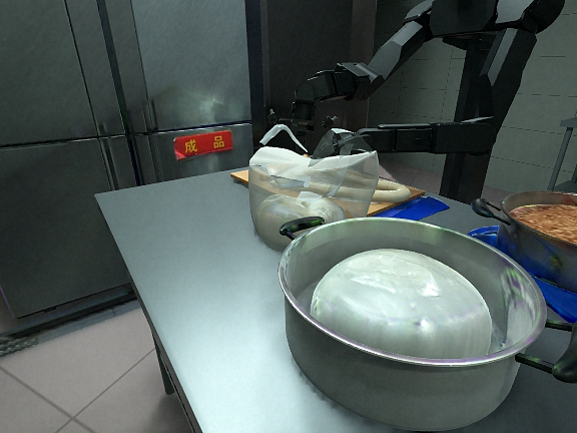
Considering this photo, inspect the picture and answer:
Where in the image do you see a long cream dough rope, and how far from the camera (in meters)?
(394,188), 0.894 meters

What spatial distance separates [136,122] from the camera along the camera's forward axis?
1.48m

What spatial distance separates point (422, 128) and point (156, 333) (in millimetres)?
849

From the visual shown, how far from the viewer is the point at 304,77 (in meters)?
1.95

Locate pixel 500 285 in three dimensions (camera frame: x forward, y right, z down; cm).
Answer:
(43.3, 28.2, 9.1)

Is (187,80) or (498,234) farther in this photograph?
(187,80)

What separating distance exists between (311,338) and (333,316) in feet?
0.22

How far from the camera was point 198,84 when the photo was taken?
1568 mm

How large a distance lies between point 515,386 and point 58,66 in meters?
1.63

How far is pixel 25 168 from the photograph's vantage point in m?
1.33

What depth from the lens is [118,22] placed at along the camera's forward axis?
132.9 centimetres

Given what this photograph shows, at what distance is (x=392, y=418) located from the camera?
1.039 feet

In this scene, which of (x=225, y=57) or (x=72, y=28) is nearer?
(x=72, y=28)

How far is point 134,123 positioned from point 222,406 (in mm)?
1407

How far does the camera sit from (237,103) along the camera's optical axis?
67.06 inches

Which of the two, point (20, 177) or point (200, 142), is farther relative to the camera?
point (200, 142)

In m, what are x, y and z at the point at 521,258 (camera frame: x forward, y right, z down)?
(0.560, 0.402, 0.072)

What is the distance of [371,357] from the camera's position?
0.974 ft
